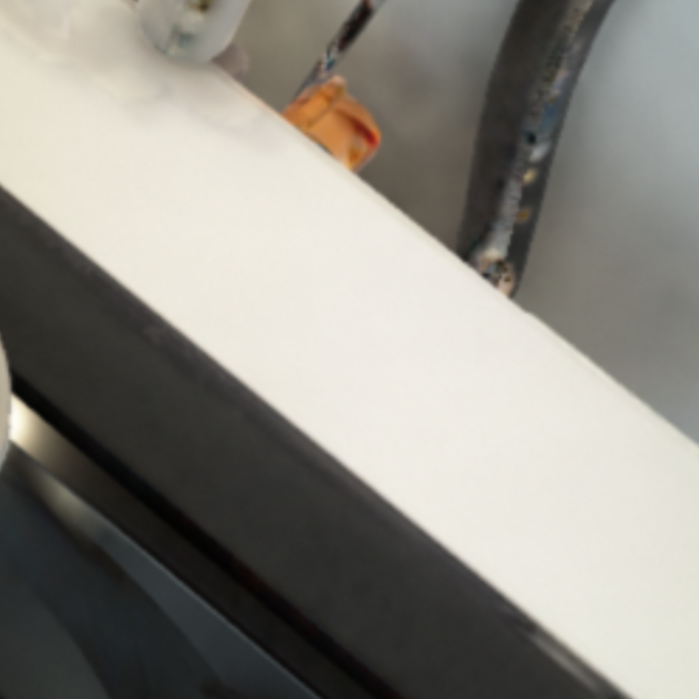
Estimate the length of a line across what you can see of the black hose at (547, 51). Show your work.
Real size ≈ 3.7 cm
Edge pixels: (504, 34), (583, 65)
Size in pixels = √((583 - 504)² + (65 - 34)²) = 85 px
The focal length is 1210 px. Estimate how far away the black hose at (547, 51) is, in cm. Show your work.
Distance from the camera = focal length × real size / size in pixels = 1210 × 3.7 / 85 = 52.7 cm
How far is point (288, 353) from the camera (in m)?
0.376
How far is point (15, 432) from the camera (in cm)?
34.2
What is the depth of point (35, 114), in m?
0.391
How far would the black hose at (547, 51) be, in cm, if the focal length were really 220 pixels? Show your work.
Distance from the camera = focal length × real size / size in pixels = 220 × 3.7 / 85 = 9.6 cm
